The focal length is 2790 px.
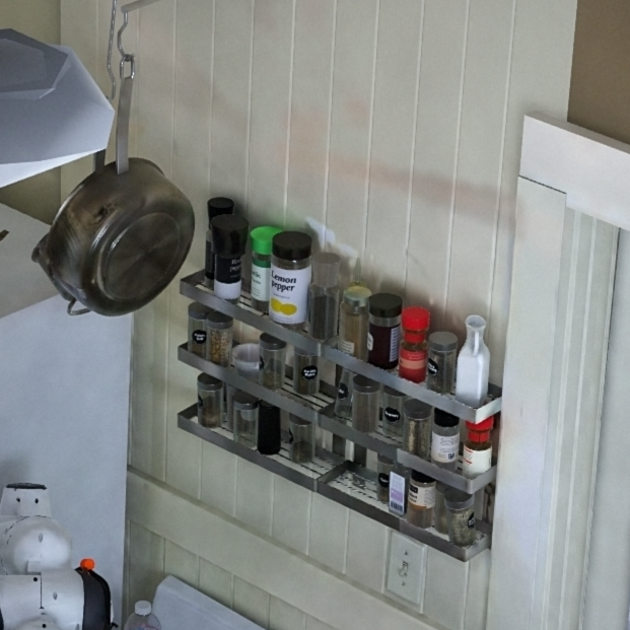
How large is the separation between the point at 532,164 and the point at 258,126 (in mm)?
569

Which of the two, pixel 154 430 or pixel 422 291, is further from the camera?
pixel 154 430

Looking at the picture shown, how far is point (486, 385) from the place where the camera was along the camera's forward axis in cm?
428.4

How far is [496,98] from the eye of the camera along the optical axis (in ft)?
13.503

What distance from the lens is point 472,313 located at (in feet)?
14.083

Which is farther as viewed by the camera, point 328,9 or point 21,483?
point 21,483

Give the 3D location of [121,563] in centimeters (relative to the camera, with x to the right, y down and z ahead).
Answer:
(-34.4, 44.1, 494.9)

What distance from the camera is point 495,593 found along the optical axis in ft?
14.524

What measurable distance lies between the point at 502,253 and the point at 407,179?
199 millimetres

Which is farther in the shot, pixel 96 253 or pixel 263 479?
pixel 263 479

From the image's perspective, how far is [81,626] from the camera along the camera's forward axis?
406.1 centimetres

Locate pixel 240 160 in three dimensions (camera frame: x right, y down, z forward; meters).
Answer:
(-0.120, -0.250, 4.519)

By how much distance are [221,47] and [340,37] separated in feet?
0.852

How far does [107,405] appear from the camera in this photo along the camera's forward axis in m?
4.766

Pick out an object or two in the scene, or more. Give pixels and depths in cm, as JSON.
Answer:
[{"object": "clear water bottle", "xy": [145, 626], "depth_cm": 472.7}, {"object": "hanging metal pan", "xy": [114, 267], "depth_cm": 431.9}, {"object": "black cap grinder", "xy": [234, 243], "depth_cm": 448.4}, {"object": "white cruet", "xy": [472, 397], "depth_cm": 426.7}]

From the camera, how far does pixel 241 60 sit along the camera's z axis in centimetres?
444.1

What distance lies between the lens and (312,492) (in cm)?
467.0

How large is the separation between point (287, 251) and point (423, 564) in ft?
1.878
